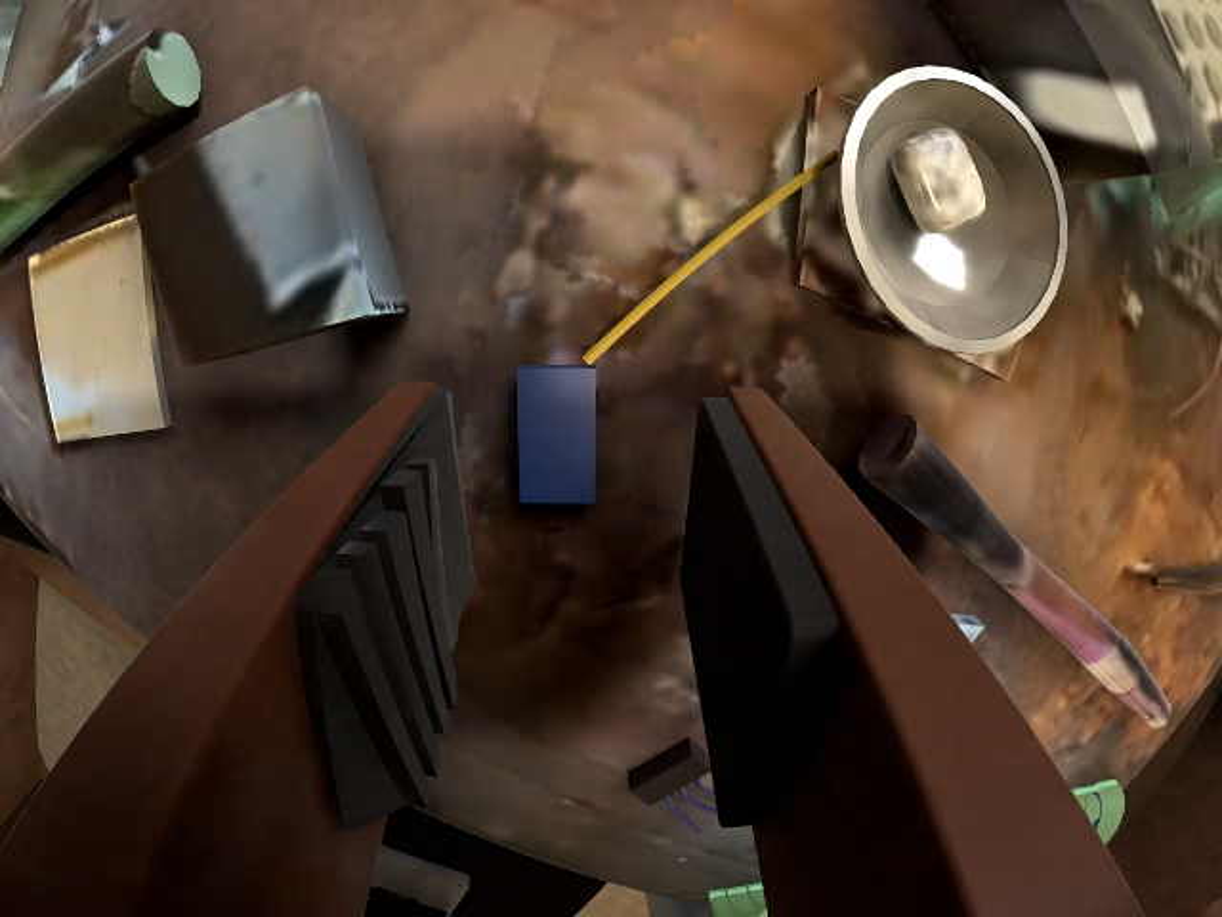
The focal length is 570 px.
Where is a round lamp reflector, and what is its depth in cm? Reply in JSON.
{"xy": [911, 220], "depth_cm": 6.6}
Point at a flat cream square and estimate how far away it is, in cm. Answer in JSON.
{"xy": [96, 314], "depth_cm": 6.6}
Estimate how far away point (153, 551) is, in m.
0.081
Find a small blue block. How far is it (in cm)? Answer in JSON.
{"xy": [550, 413], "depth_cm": 7.2}
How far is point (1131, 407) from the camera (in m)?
0.081
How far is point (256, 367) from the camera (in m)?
0.073
